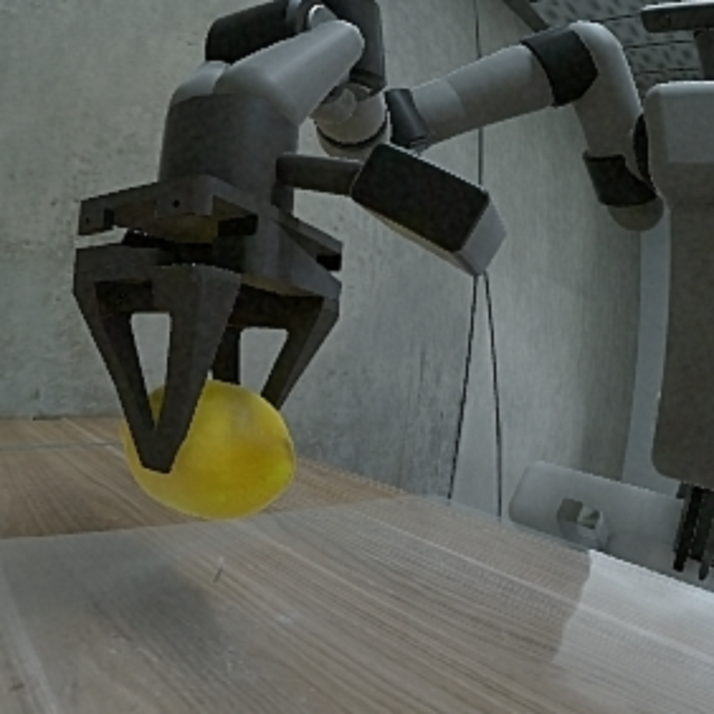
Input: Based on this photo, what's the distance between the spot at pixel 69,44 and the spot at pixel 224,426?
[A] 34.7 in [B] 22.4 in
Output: A
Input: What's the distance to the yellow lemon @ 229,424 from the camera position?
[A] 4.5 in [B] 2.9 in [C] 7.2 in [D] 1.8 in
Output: C
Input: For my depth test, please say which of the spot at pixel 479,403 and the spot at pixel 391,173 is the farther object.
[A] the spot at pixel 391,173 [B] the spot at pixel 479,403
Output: B
